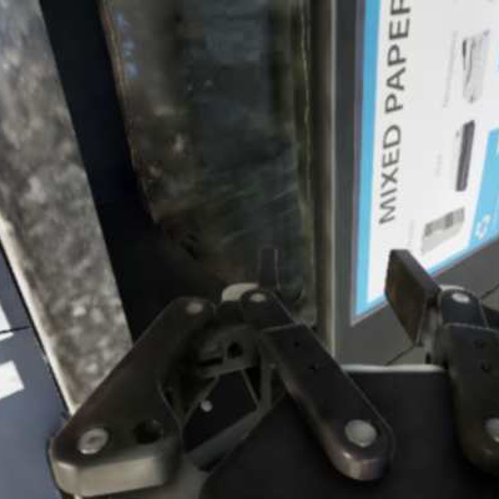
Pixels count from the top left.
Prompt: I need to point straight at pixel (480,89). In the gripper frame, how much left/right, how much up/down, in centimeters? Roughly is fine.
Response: right: 14 and up: 6

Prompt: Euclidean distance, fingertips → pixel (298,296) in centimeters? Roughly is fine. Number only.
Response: 21

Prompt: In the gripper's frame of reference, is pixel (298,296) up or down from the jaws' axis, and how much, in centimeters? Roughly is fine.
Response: down: 12

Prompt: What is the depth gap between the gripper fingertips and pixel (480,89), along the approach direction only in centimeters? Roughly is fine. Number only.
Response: 19

